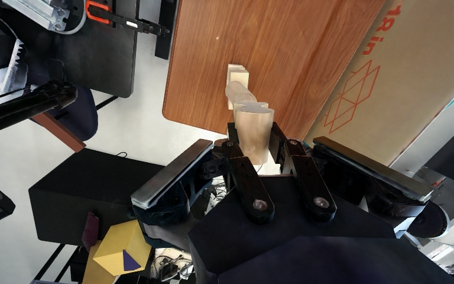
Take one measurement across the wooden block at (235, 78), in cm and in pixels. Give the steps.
Physical size ≈ 3.1 cm
Edge pixels: (228, 78), (248, 79)
Size in the image = √((248 - 228)² + (79 - 78)²) = 20 px
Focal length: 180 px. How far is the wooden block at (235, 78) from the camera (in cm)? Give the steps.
Distance = focal length × physical size / size in the image = 180 × 3.1 / 20 = 27.9 cm
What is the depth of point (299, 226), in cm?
7.3
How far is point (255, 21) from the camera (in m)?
0.327
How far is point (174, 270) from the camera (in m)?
1.056
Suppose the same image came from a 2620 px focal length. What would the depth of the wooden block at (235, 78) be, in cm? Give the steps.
Distance = focal length × physical size / size in the image = 2620 × 3.1 / 20 = 406.1 cm
